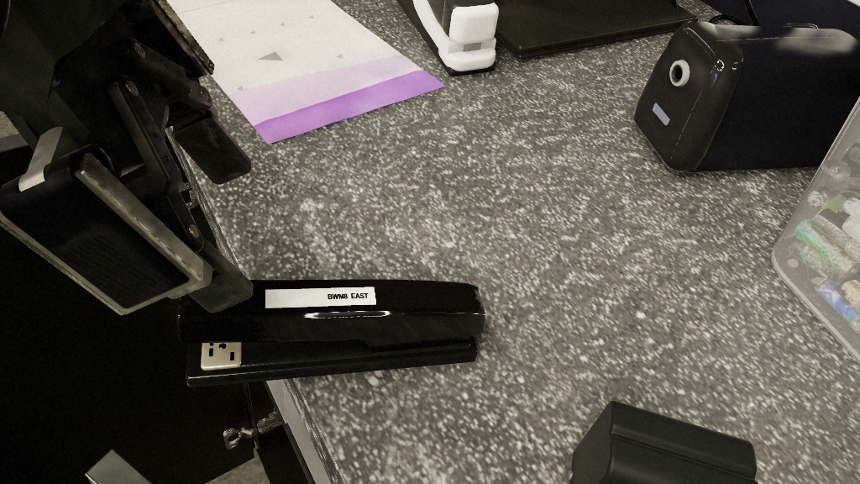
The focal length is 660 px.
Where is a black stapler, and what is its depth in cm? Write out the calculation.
Location: (252, 344)
Edge pixels: (179, 337), (483, 309)
Span in pixels = √((483 - 179)² + (337 - 309)²) = 305 px
Real span ≈ 16.4 cm
Distance = focal length · real span / span in pixels = 660 · 16.4 / 305 = 35.5 cm
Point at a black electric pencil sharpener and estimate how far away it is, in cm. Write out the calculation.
Location: (760, 73)
Edge pixels: (745, 170), (748, 26)
Span in pixels = √((748 - 745)² + (170 - 26)²) = 144 px
Real span ≈ 11.5 cm
Distance = focal length · real span / span in pixels = 660 · 11.5 / 144 = 52.7 cm
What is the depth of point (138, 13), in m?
0.279
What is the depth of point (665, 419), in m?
0.311
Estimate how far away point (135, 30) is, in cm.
30.3
